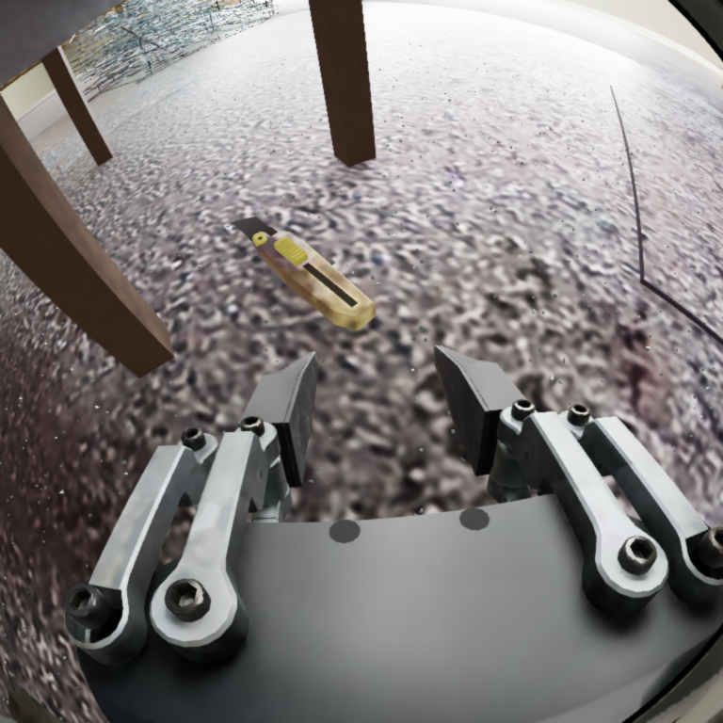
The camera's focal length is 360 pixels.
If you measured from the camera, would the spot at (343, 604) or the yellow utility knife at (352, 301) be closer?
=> It's the spot at (343, 604).
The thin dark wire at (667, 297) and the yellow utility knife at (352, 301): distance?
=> approx 8.7 in
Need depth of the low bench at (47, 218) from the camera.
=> About 3.8 in.
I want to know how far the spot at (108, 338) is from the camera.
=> It's about 6.3 in away.
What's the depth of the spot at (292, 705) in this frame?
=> Roughly 1.0 in.
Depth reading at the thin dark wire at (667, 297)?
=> 7.3 in or so.
